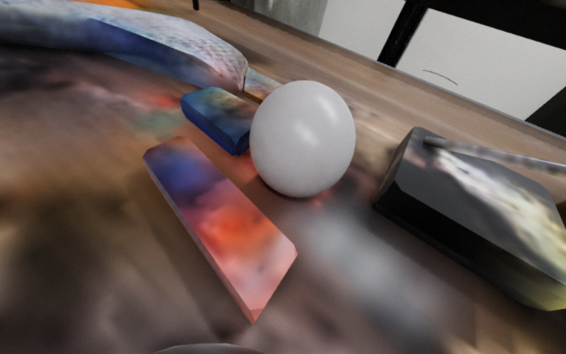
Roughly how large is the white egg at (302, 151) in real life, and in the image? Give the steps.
Real size ≈ 4.6 cm
Opposite edges: (302, 80), (302, 197)
Size in pixels = 197 - 80 = 117 px
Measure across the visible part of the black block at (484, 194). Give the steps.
Real size ≈ 5.2 cm
Opposite edges: (466, 268), (496, 149)
Size in pixels = √((496 - 466)² + (268 - 149)²) = 123 px
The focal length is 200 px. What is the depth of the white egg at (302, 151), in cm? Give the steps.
Depth = focal length · real size / size in pixels = 200 · 4.6 / 117 = 7.9 cm
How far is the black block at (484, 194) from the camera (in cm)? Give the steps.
Depth = focal length · real size / size in pixels = 200 · 5.2 / 123 = 8.5 cm
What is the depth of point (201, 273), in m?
0.067
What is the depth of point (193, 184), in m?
0.074
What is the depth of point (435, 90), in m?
0.251
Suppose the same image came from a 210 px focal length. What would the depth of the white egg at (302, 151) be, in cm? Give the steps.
Depth = focal length · real size / size in pixels = 210 · 4.6 / 117 = 8.3 cm
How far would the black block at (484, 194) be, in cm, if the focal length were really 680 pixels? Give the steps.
Depth = focal length · real size / size in pixels = 680 · 5.2 / 123 = 28.7 cm
